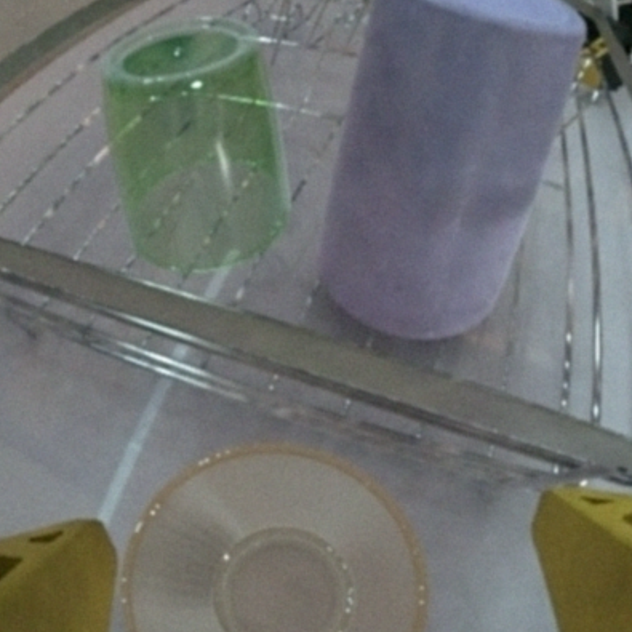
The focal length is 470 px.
What's the left-right and up-down distance between where the gripper is pointing and the metal wire dish rack at column 399, row 375, in centimetres?
Right by 1.5 cm, up by 2.9 cm

Which way should you move, and how far in each direction, so you point directly at the beige amber cup at column 292, row 628, in centimetres?
Left by 1.2 cm, down by 8.7 cm

From the fingertips, how far forward (along the gripper axis) is the metal wire dish rack at column 399, row 375, in centimetres?
1.1 cm

how far in front of the tool tip is the short green cup at column 204, row 116, along the approach
In centimetres, please.
9.8 cm

In 3D, how far are the fingertips from the spot at pixel column 488, row 520, in centimetres?
12.2 cm

How far is the short green cup at column 204, row 116 from the tool's pointing line, up or down, in the wrist camera image, in centimetres?
Up by 8.7 cm

